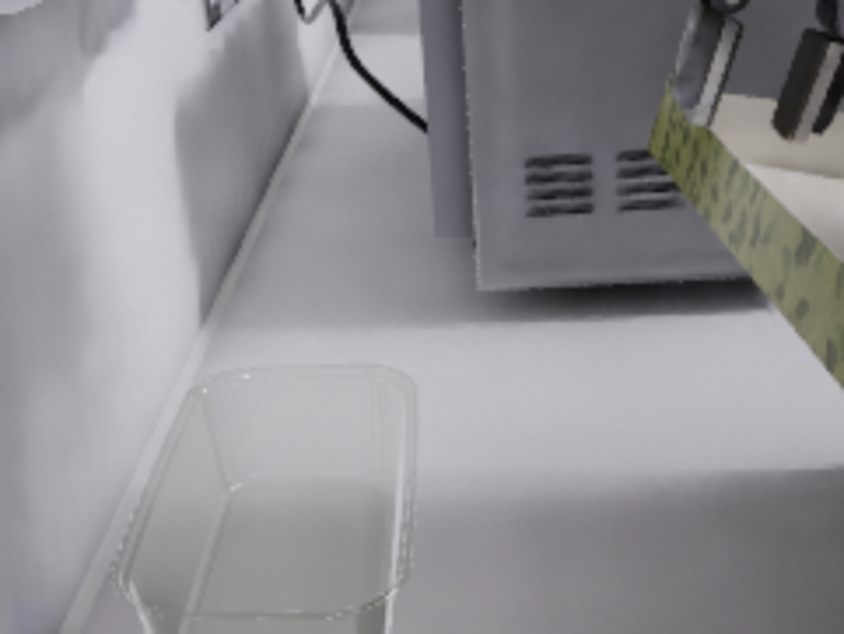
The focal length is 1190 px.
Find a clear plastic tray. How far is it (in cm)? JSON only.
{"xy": [285, 551], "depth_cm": 52.2}
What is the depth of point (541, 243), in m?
0.692
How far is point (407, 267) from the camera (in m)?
0.806
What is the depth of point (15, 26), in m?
0.477
